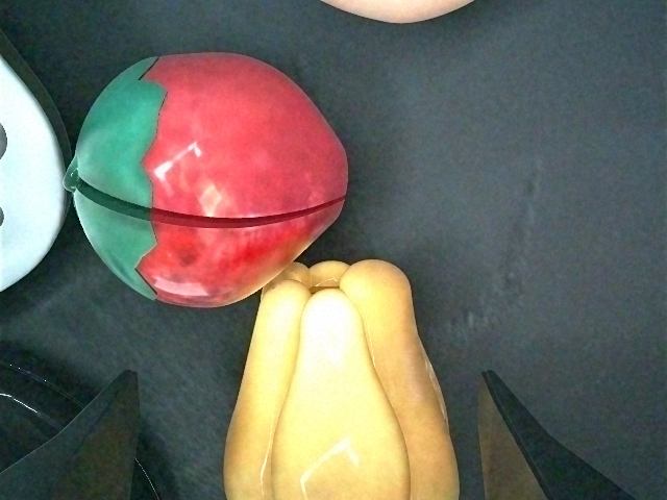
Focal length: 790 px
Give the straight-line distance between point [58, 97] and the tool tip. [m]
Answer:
0.08
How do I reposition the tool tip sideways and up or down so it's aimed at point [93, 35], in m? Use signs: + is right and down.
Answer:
(-0.05, -0.07)
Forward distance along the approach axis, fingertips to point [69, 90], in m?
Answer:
0.02
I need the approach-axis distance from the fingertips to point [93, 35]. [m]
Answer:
0.02
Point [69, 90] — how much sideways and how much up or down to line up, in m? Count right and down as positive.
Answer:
(-0.05, -0.06)
